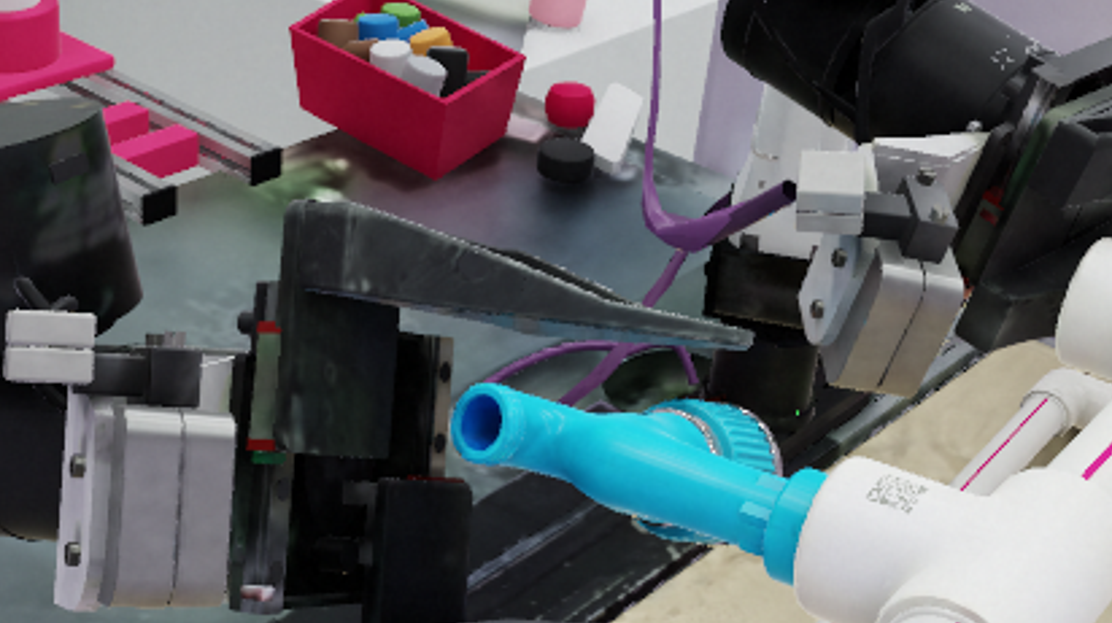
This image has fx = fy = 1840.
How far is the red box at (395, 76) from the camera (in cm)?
149.6
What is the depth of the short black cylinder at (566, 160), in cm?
141.3
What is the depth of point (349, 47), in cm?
150.1
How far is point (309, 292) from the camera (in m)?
0.440
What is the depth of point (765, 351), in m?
1.084
